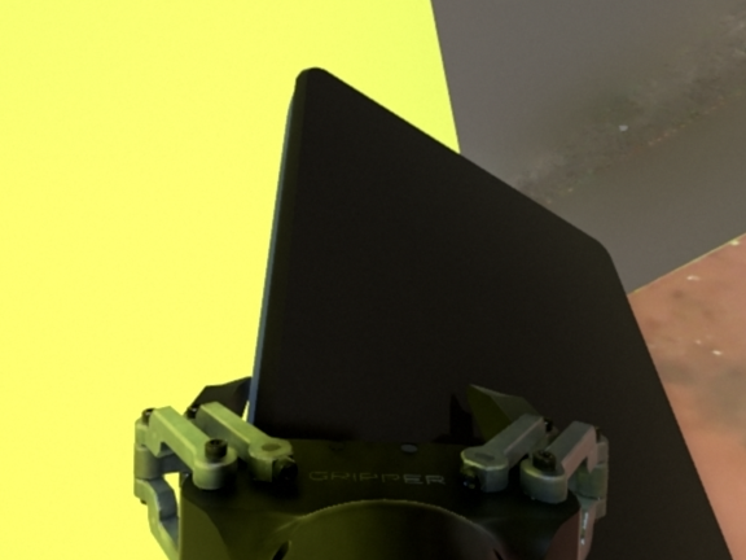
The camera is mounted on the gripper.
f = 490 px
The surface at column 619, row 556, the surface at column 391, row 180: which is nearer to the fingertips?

the surface at column 391, row 180

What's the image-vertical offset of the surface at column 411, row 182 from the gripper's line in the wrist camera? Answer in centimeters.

up 10.0 centimeters

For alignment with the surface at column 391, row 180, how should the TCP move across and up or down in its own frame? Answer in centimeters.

right 2.4 centimeters / up 10.0 centimeters

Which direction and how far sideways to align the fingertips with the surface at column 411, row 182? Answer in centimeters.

right 3.8 centimeters

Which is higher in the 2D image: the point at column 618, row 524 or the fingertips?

the fingertips

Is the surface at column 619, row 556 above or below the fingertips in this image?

below

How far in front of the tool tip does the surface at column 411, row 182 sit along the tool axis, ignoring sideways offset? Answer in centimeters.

9.3 centimeters

